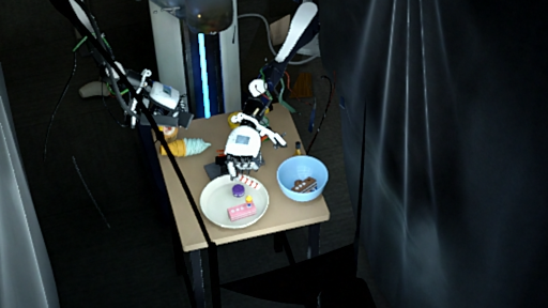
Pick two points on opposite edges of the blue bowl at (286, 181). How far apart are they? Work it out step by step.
True span ≈ 14.6 cm
Opposite edges: (277, 178), (327, 178)
Span in pixels = 327 - 277 = 50 px
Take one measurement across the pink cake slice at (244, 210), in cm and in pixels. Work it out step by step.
True span ≈ 8.3 cm
Opposite edges: (227, 215), (255, 207)
Span in pixels = √((255 - 227)² + (215 - 207)²) = 29 px
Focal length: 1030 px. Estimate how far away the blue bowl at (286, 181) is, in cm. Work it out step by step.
Depth = focal length × true span / span in pixels = 1030 × 14.6 / 50 = 300.8 cm
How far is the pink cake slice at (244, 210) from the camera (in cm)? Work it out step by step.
Depth = focal length × true span / span in pixels = 1030 × 8.3 / 29 = 294.8 cm
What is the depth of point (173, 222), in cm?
351.1
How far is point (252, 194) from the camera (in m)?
3.028
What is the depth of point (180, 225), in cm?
296.0
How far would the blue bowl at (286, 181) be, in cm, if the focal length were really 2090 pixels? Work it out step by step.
Depth = focal length × true span / span in pixels = 2090 × 14.6 / 50 = 610.3 cm
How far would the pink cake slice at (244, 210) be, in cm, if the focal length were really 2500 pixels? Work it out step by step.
Depth = focal length × true span / span in pixels = 2500 × 8.3 / 29 = 715.5 cm
